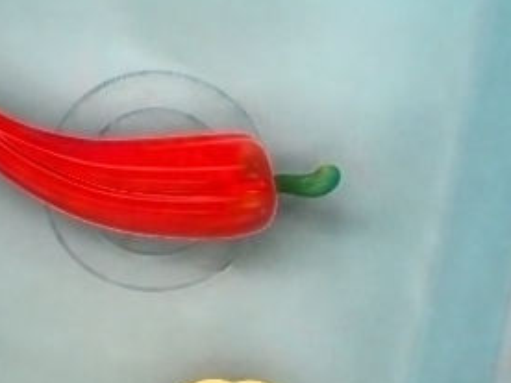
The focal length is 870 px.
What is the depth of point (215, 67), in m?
0.24
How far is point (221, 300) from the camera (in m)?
0.24
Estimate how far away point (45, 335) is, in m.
0.24
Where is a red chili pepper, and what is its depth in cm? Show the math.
Position in the image: (228, 200)
Edges: (126, 232), (141, 139)
Apparent size = sqrt((141 - 126)^2 + (232 - 139)^2) = 94 px
Real size: about 2.5 cm
Depth = focal length * real size / apparent size = 870 * 2.5 / 94 = 23.1 cm
